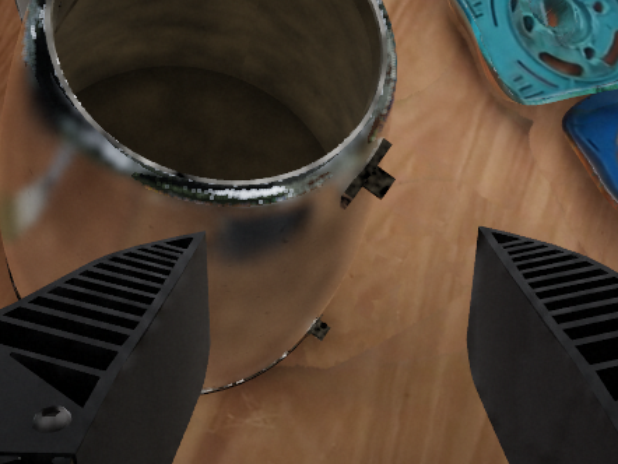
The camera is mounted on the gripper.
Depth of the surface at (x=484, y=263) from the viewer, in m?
I'd estimate 0.123 m.
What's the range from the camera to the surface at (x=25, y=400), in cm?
I'd estimate 8.1 cm.
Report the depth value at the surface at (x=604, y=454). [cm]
Close to 7.6 cm.
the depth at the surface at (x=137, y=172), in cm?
18.1 cm from the camera.
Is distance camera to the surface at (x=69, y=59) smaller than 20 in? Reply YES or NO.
YES
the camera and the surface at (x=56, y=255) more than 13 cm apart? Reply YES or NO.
YES
